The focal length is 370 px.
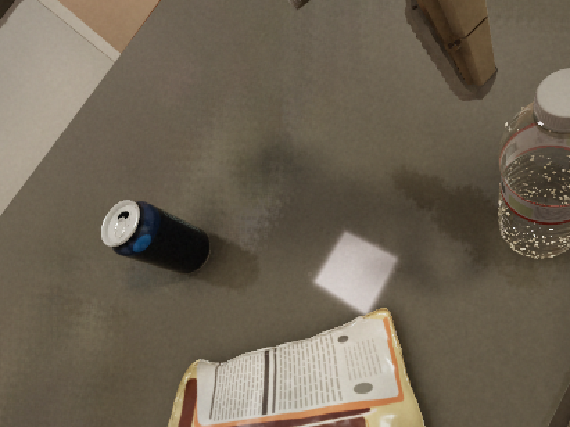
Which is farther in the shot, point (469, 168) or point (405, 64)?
point (405, 64)

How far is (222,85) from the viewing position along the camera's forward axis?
2.093 ft

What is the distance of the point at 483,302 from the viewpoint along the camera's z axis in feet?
1.076

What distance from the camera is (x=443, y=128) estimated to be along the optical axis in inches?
16.18

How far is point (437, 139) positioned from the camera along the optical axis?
409 mm

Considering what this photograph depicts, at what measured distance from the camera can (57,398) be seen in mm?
553

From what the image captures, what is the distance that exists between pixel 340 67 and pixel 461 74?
310 mm

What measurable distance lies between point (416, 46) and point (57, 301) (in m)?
0.661

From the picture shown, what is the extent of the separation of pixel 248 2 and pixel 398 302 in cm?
60.5

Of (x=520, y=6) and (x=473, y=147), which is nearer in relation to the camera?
(x=473, y=147)

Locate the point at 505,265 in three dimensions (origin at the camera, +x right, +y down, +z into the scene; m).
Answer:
(0.206, 0.048, 0.330)

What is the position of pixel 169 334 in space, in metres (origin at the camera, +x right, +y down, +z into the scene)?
(-0.145, 0.156, 0.497)

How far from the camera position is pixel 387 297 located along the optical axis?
0.374 meters

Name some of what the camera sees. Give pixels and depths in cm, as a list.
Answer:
- water bottle (537,226): 24.6 cm
- dark blue soda can (144,241): 42.3 cm

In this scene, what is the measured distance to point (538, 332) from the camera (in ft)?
0.980

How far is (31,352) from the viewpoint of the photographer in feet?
2.029

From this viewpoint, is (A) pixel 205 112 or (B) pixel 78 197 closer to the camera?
(A) pixel 205 112

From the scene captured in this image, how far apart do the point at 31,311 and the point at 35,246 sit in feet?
0.417
